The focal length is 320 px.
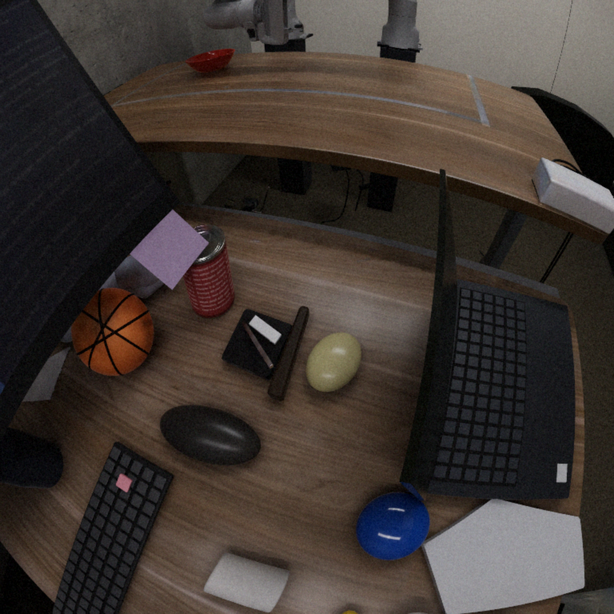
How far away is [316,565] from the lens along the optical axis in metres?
0.258

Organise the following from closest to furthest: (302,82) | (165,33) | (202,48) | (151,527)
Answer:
(151,527) → (302,82) → (165,33) → (202,48)

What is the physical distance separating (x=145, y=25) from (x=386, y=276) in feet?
4.728

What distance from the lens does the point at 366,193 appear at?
1722 millimetres

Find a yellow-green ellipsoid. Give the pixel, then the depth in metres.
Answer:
(326, 367), 0.348 metres

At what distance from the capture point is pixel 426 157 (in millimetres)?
413

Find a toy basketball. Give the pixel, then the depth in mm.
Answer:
(117, 316), 331 mm

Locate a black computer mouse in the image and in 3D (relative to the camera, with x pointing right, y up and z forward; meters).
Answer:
(233, 438), at (-0.078, -0.141, 0.312)

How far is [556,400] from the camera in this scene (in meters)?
0.316

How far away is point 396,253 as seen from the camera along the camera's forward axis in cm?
48.4

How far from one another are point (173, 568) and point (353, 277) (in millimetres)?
457

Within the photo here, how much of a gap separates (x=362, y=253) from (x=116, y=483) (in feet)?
1.562

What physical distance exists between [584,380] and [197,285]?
5.225ft

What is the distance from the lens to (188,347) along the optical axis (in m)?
0.410

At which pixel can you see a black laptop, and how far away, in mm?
(476,353), 362 mm

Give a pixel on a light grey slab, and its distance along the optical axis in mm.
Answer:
[510, 547], 233 mm

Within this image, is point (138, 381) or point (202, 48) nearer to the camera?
point (138, 381)

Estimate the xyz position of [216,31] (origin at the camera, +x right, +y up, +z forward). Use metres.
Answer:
(-0.498, 1.513, 1.223)

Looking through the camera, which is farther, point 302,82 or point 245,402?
point 302,82

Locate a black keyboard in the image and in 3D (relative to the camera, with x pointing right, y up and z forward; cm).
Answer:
[137, 507], at (-19.8, -23.3, 28.0)

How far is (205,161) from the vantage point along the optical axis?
1628 mm

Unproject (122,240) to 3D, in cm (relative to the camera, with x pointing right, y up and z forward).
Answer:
(-19.9, 7.2, 29.7)

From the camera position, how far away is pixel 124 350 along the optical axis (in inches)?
13.18
